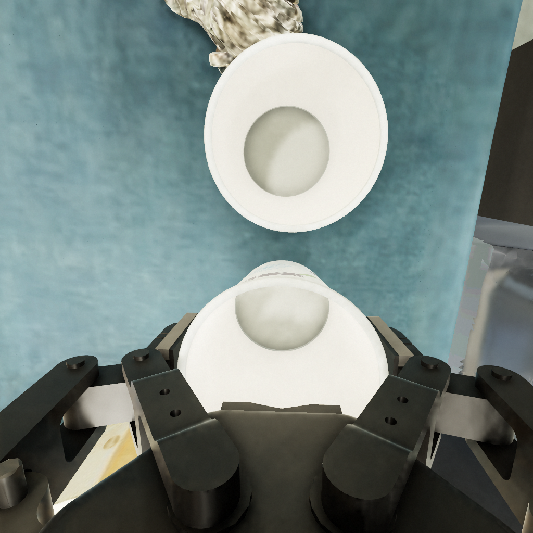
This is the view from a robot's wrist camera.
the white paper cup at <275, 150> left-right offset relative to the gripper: left: 0.5 cm
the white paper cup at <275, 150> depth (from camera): 20.5 cm
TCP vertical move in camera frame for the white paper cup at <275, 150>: up
